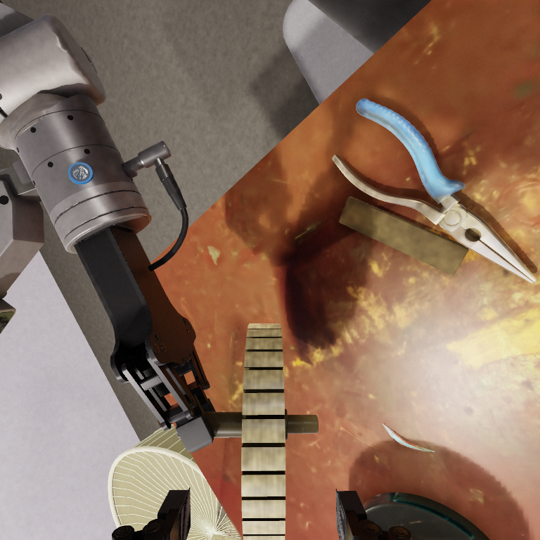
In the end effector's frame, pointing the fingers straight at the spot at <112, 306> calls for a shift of 3.7 in left and 3.2 in up.
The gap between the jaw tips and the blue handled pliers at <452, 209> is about 8.4 in.
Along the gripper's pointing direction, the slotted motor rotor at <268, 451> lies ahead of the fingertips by 0.7 in.
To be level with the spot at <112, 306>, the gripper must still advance 2.4 in.
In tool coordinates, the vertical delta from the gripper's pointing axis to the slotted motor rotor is 0.6 in up.
